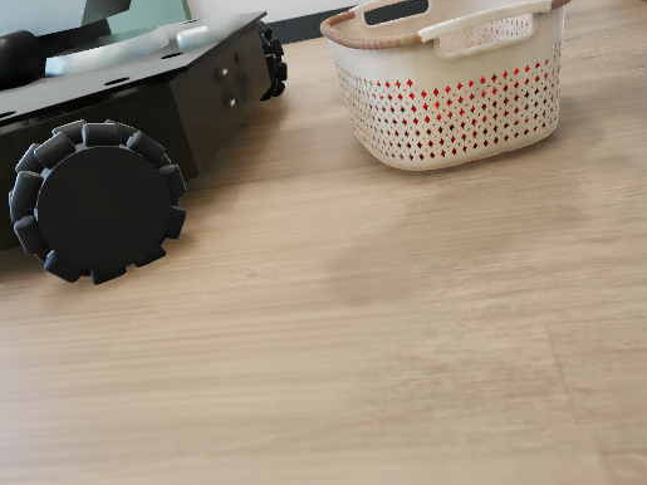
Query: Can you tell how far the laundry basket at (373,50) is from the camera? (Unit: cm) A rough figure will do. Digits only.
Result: 56
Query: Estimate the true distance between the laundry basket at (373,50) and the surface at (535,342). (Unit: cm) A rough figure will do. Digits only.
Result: 33
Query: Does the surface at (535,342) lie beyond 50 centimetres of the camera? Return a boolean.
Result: False
